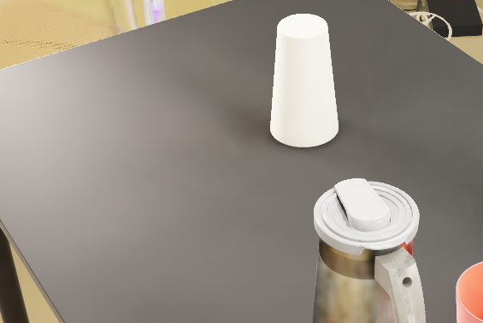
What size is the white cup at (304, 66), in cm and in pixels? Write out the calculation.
True span: about 16.5 cm
Endpoints: (304, 13), (304, 147)
Apparent span = 147 - 13 = 134 px
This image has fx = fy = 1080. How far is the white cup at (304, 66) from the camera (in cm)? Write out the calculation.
Distance from the camera = focal length * true span / apparent span = 1080 * 16.5 / 134 = 133.0 cm
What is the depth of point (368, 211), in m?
0.878
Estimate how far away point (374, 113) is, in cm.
142.2
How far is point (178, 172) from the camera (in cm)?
133.4
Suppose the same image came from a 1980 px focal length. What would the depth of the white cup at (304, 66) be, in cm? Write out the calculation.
Distance from the camera = focal length * true span / apparent span = 1980 * 16.5 / 134 = 243.8 cm
